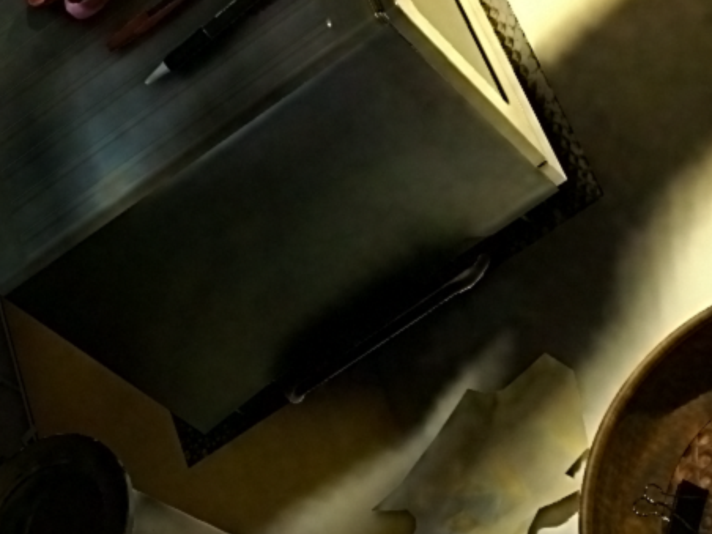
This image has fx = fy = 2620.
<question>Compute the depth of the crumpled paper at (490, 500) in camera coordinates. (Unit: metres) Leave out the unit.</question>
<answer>1.65</answer>
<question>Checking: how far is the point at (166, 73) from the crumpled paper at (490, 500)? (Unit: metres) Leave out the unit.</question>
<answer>0.34</answer>
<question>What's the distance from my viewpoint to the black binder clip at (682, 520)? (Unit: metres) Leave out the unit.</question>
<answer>1.55</answer>
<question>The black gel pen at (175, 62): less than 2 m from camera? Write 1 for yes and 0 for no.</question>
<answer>1</answer>
